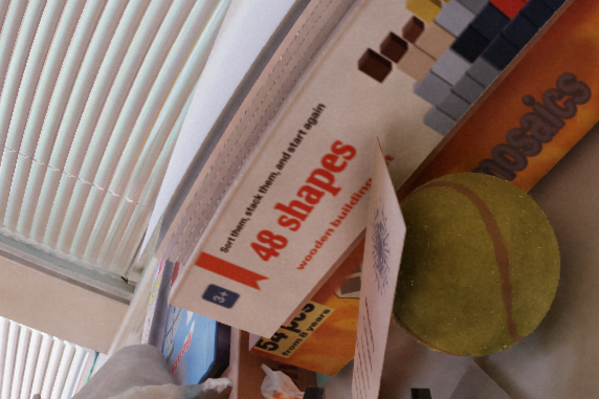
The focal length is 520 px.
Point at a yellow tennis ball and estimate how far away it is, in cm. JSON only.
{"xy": [487, 259], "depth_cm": 14.7}
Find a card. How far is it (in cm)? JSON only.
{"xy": [384, 234], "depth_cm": 15.7}
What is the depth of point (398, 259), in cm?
13.9
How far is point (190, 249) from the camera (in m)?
0.200
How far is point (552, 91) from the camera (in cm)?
17.7
